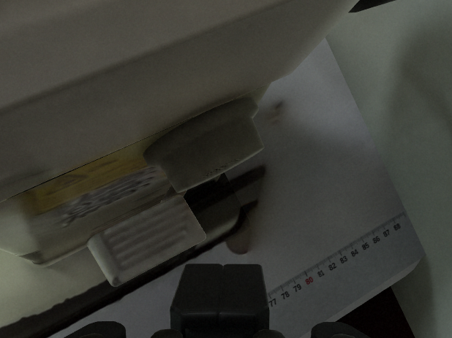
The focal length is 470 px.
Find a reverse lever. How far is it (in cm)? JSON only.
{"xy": [156, 232], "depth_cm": 22.0}
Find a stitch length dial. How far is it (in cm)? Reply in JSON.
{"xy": [196, 146], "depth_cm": 16.1}
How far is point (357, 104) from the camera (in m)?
0.34
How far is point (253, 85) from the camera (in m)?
0.16
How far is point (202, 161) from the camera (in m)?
0.16
